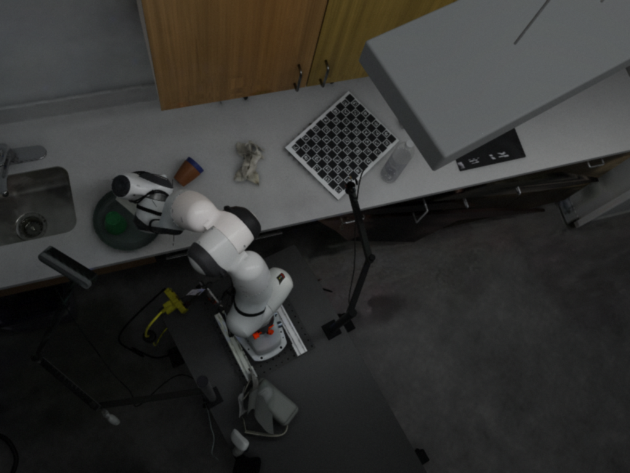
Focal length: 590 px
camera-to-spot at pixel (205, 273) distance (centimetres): 157
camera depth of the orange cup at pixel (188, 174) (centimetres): 220
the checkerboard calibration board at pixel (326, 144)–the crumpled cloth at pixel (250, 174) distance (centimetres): 34
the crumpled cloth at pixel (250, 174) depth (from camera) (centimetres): 228
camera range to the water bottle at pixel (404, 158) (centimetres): 216
